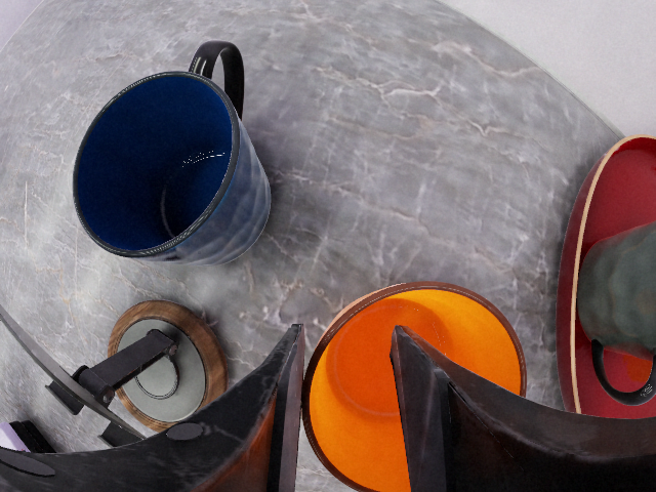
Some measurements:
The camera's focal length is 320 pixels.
Judging by eye, the dark blue mug seen at <195, 188> is 7.7 inches from the camera.
The spot at <195, 314> is at a depth of 7.4 inches.
The spot at <535, 132> has a depth from the camera of 8.1 inches.
From where the picture was taken, the round phone stand seen at <178, 356> is about 7.0 inches away.
In camera coordinates, the spot at <54, 40> has a depth of 9.5 inches.
